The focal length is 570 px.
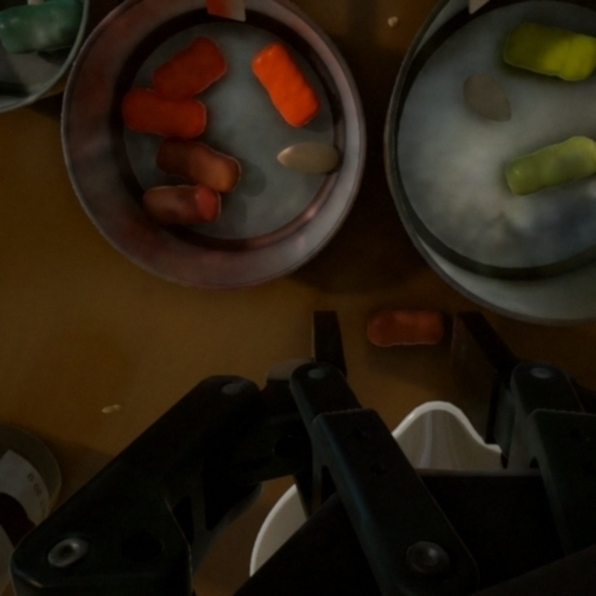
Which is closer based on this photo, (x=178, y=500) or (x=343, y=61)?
(x=178, y=500)

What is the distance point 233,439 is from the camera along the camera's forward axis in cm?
11.6

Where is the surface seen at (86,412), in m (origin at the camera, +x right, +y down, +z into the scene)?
(-0.074, 0.040, 0.197)

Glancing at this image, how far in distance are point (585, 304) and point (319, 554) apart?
9.8 cm

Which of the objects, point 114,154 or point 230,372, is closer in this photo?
point 114,154

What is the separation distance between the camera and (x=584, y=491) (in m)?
0.082

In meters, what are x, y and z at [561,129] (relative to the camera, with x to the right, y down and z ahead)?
(0.074, -0.047, 0.158)

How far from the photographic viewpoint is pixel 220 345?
189 millimetres

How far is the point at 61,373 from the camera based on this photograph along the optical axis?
19.2 cm

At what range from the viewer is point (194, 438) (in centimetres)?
10.1

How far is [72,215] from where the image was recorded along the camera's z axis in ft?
0.569

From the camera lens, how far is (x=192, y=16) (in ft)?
0.500

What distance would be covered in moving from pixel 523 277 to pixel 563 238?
0.016m

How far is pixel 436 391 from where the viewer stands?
0.638 ft

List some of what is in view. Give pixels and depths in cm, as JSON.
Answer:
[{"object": "red sweet", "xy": [186, 66], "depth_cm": 15.0}, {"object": "pumpkin seed", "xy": [306, 153], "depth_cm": 16.3}, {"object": "orange jelly sweet", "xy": [424, 329], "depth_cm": 17.8}, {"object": "yellow jelly sweet", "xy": [536, 176], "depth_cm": 15.4}]

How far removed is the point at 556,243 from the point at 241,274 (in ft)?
0.303

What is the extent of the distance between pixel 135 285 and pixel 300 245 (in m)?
0.059
